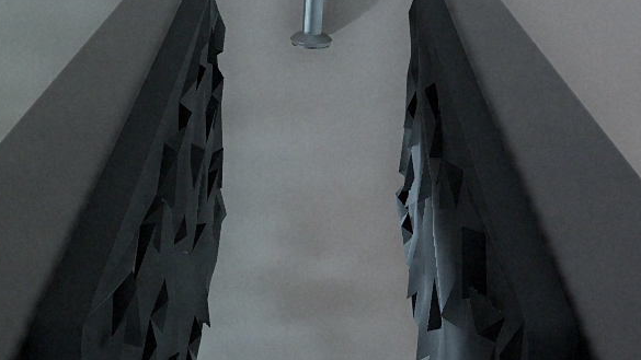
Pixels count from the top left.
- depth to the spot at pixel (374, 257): 12.5cm
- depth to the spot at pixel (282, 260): 12.5cm
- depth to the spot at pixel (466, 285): 4.9cm
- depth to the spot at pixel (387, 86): 11.6cm
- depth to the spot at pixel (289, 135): 11.8cm
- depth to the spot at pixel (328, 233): 12.4cm
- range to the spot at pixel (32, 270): 4.1cm
